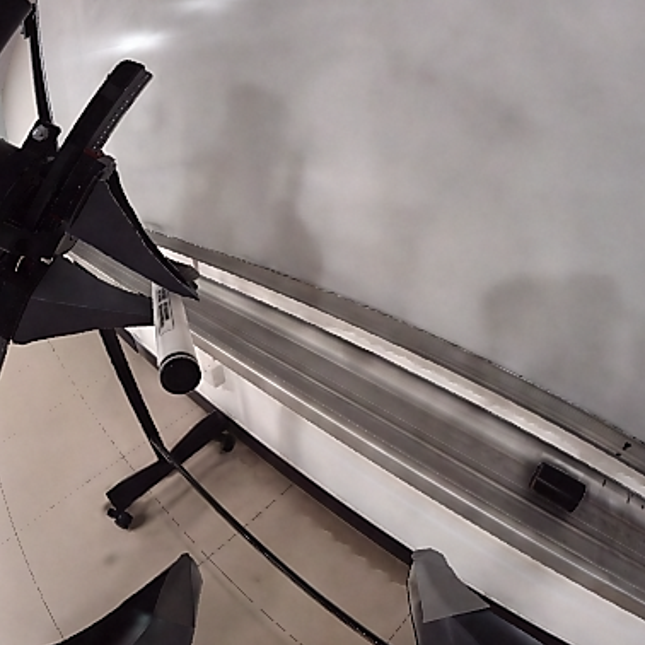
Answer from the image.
The Euclidean distance from the gripper fingertips to the white marker located at (x=171, y=350) is 8.7 cm.
Counting only the direction the gripper points, the surface at (x=463, y=255) is ahead of the jaw tips by 11.4 cm.
In the end effector's own frame, reaching the surface at (x=466, y=209) takes a move of 7.9 cm right, 11.2 cm up and 10.2 cm forward.
